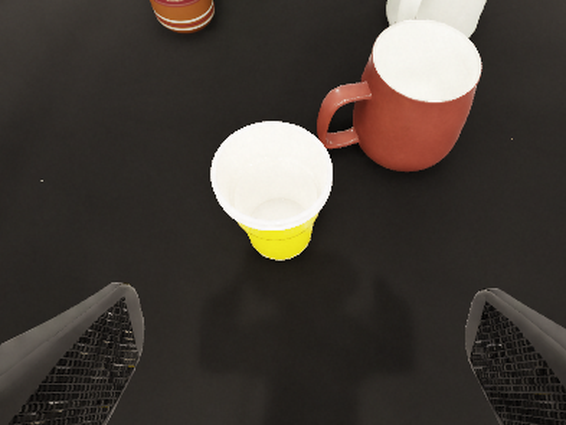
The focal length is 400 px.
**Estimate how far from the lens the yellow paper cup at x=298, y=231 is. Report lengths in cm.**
26.5 cm

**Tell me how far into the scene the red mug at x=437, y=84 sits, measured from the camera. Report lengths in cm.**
35.5 cm

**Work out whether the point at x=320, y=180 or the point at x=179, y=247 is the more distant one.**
The point at x=179, y=247

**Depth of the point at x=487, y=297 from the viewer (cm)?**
10.1 cm

